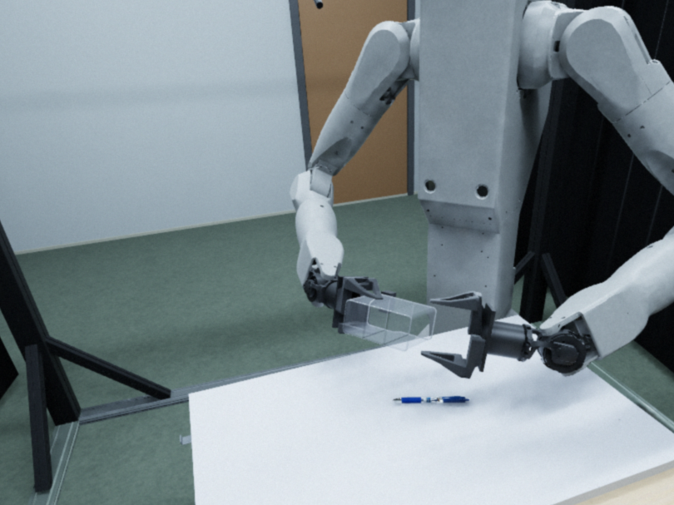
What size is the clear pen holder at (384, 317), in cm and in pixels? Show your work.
Actual size ≈ 15.9 cm
Edges: (344, 310), (432, 332)
Size in the image = sqrt((432 - 344)^2 + (332 - 310)^2) = 91 px
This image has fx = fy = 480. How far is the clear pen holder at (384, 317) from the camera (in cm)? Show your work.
Distance from the camera = focal length * actual size / size in the image = 480 * 15.9 / 91 = 83.9 cm
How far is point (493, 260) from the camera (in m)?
1.130
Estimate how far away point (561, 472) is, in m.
0.768
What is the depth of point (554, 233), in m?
2.146
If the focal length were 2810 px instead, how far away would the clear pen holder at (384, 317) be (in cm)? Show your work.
Distance from the camera = focal length * actual size / size in the image = 2810 * 15.9 / 91 = 491.0 cm
